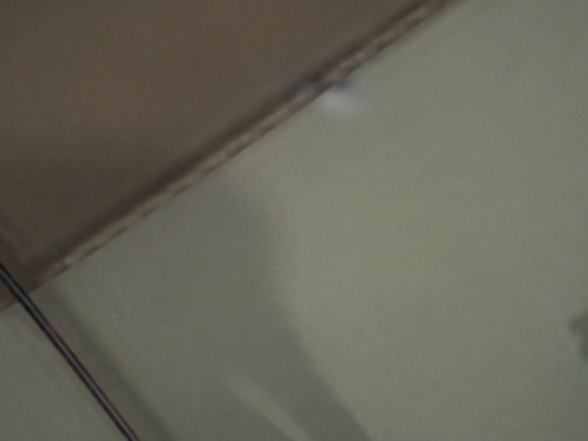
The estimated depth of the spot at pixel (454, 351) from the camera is 11 cm.
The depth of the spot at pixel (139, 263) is 11 cm.
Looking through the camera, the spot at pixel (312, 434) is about 12 cm away.
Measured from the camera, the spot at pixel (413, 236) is 11 cm away.
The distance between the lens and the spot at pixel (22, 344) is 12 cm.
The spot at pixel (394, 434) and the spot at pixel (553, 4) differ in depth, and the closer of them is the spot at pixel (553, 4).
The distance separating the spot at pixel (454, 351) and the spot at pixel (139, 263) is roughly 7 cm.
